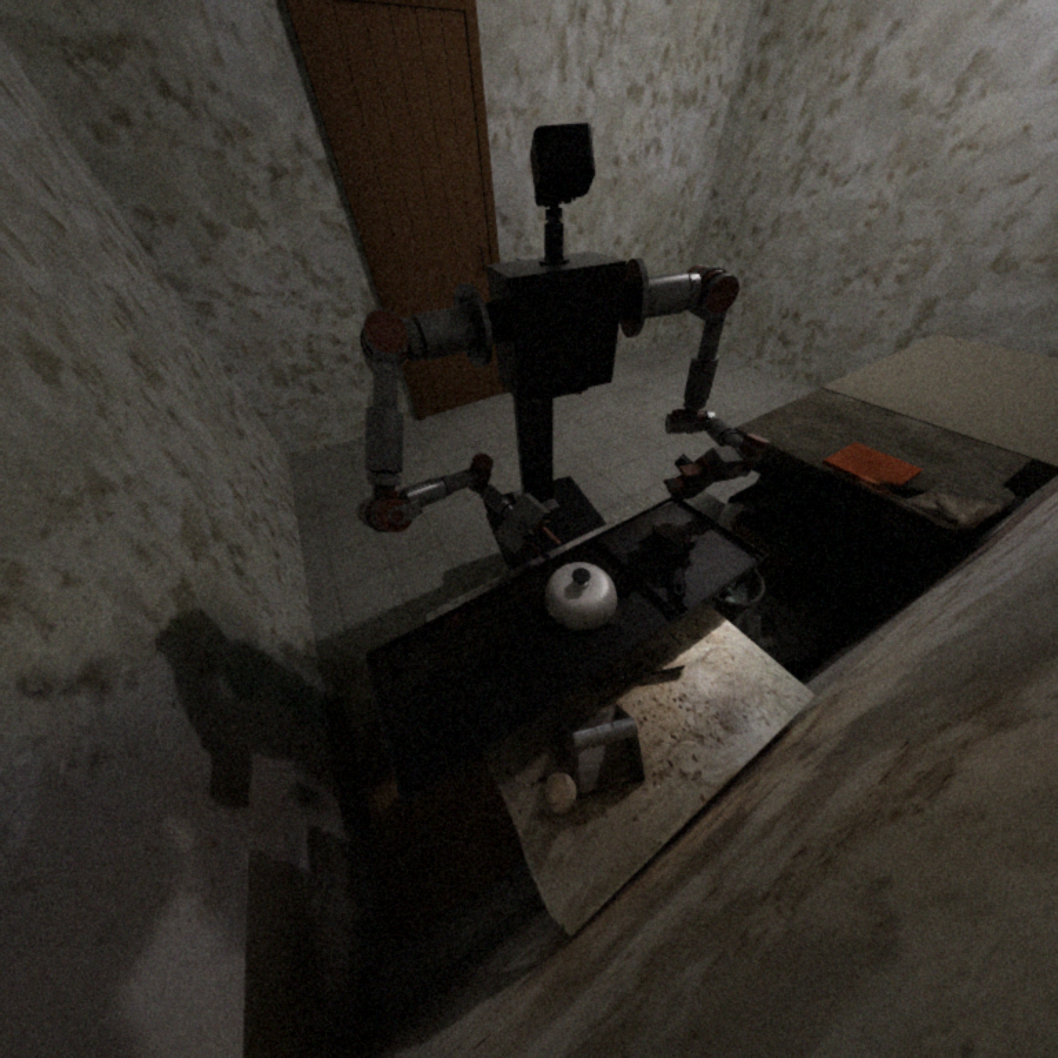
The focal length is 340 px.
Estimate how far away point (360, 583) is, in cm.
181.6
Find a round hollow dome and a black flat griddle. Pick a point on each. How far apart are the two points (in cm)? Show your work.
Round hollow dome: pixel (583, 604), depth ≈ 69.2 cm
Black flat griddle: pixel (449, 671), depth ≈ 66.6 cm
Offset across the image ≈ 29.7 cm
Depth offset = 69.2 - 66.6 = 2.6 cm
Total distance = √(offset across the image² + depth offset²) = √(29.7² + 2.6²) = 29.8 cm
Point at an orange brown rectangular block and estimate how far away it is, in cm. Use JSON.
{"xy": [875, 471], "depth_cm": 104.6}
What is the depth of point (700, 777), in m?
0.586
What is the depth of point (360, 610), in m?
1.698
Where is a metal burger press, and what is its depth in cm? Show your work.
Location: (601, 758)
Opposite edges: (569, 760), (639, 741)
Size in pixels = √((639 - 569)² + (760 - 741)²) = 73 px
Actual size ≈ 12.4 cm
Distance from the camera = focal length · actual size / size in pixels = 340 · 12.4 / 73 = 57.8 cm
